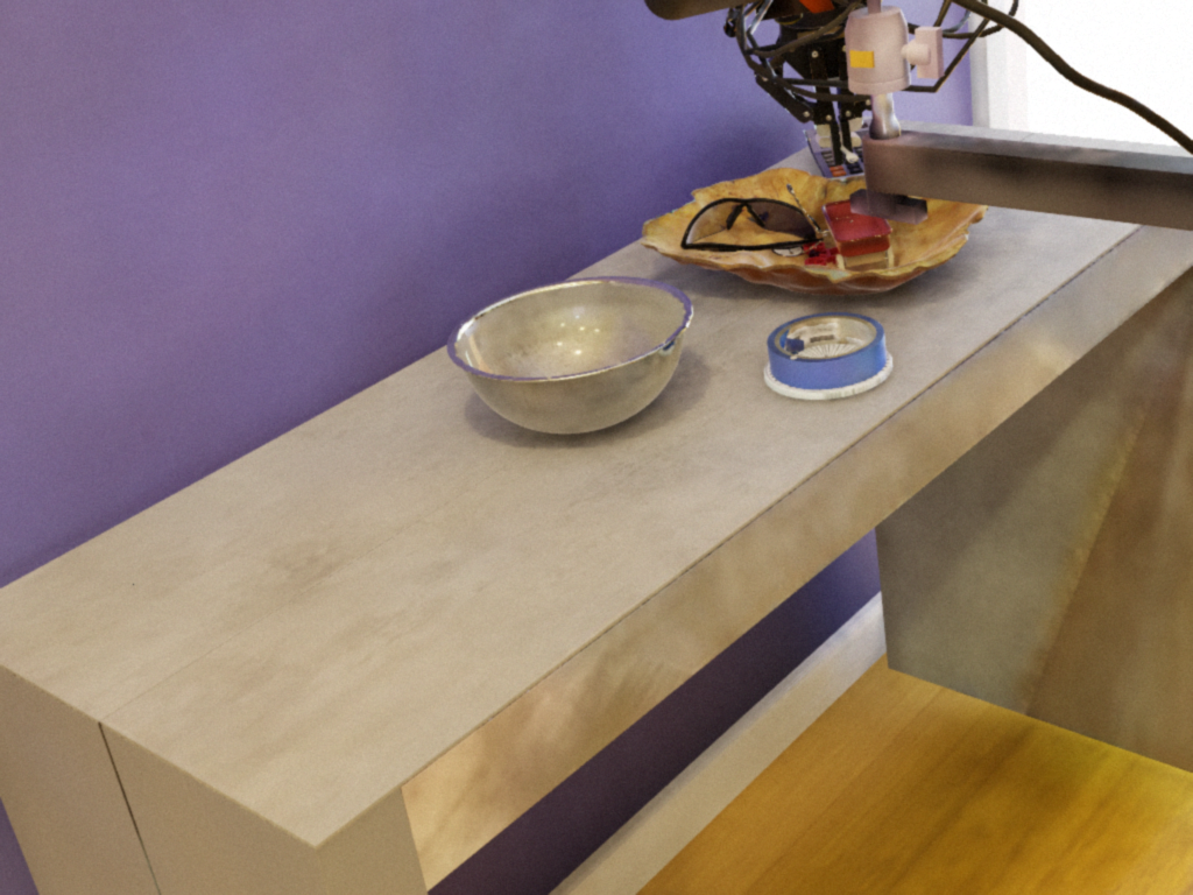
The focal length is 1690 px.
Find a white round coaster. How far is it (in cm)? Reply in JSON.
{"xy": [888, 368], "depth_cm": 134.5}
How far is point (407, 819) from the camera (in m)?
0.991
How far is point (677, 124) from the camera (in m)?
1.768
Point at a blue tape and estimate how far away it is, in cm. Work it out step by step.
Position in the image: (818, 368)
Opposite edges: (768, 357), (885, 344)
Apparent size = √((885 - 768)² + (357 - 344)²) = 118 px
True size ≈ 9.2 cm
Distance from the camera = focal length · true size / apparent size = 1690 · 9.2 / 118 = 131.8 cm
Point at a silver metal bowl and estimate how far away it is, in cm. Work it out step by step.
Position in the image: (615, 335)
Opposite edges: (466, 376), (683, 336)
Apparent size = √((683 - 466)² + (376 - 336)²) = 221 px
True size ≈ 17.2 cm
Distance from the camera = focal length · true size / apparent size = 1690 · 17.2 / 221 = 131.5 cm
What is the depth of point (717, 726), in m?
2.057
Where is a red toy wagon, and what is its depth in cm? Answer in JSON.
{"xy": [866, 241], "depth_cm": 147.7}
